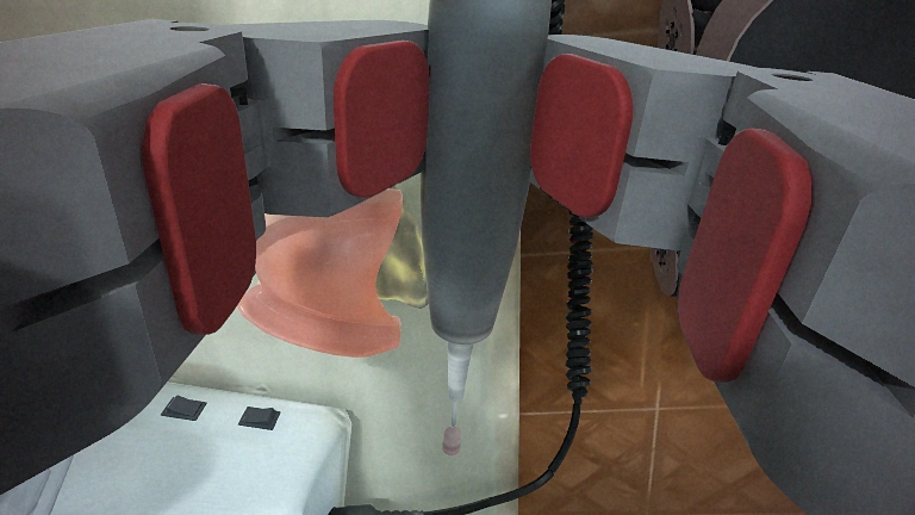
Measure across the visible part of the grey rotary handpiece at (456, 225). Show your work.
Physical span ≈ 2.7 cm
Edges: (421, 224), (520, 228)
Apparent span = sqrt((520 - 421)^2 + (228 - 224)^2) = 99 px
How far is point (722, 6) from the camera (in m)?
0.594
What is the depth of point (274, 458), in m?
0.219
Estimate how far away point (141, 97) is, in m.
0.055
